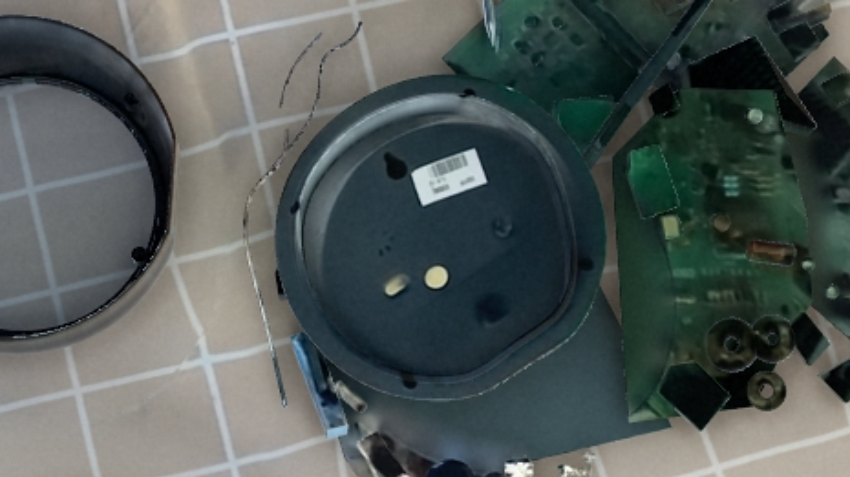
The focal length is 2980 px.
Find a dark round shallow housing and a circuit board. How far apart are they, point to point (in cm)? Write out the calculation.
Dark round shallow housing: pixel (428, 256), depth ≈ 119.7 cm
Circuit board: pixel (680, 267), depth ≈ 120.4 cm
Difference in the image plane ≈ 10.2 cm
Depth difference = 120.4 - 119.7 = 0.7 cm
Total distance = sqrt(difference in the image plane^2 + depth difference^2) = sqrt(10.2^2 + 0.7^2) = 10.2 cm
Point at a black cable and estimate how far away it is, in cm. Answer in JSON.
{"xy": [635, 95], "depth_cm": 120.9}
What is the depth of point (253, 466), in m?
1.200
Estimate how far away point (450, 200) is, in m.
1.201
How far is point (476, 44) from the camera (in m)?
1.238
